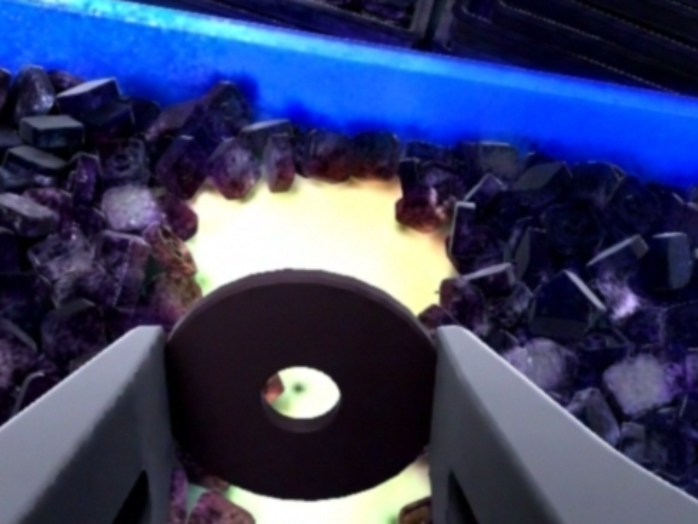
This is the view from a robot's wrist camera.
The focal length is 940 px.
The distance between the lens and the black ring at (370, 366) is 3.6 in.
The distance between the lens and the point at (137, 222) is 13.5 in.
The distance between the lens and the point at (119, 204) is 13.6 in.
The distance between the lens and the point at (196, 44) is 14.6 in.
The distance between the lens and the point at (340, 484) is 4.0 in.
